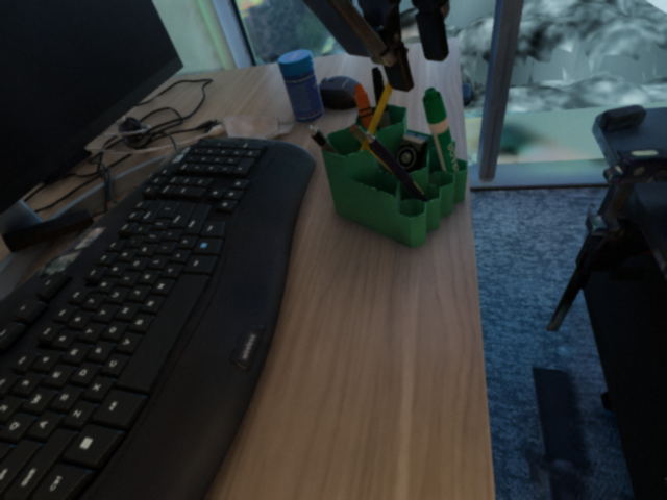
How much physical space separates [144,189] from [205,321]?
0.25m

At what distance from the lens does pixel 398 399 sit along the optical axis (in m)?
0.26

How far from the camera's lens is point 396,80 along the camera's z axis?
280 millimetres

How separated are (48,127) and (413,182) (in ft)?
1.40

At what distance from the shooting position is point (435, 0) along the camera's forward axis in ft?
0.83

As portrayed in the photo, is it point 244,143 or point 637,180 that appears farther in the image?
point 244,143

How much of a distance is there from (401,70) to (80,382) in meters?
0.34

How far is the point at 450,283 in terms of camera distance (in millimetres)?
315

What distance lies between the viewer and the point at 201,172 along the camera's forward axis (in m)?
0.45

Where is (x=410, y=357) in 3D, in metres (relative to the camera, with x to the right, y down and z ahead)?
(0.060, 0.085, 0.275)

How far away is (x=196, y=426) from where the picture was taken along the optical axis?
246 mm

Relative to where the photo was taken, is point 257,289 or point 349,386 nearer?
point 349,386

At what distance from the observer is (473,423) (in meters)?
0.24

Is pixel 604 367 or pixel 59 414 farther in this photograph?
pixel 604 367

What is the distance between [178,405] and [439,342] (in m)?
0.20

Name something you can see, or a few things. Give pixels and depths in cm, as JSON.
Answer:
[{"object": "dark purple pen", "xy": [394, 165], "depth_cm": 30.3}, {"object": "blue gum bottle", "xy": [304, 100], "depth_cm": 56.0}]

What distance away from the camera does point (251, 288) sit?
0.33 metres

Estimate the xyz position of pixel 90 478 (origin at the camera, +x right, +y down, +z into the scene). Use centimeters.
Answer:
(-15.6, 14.7, 22.5)
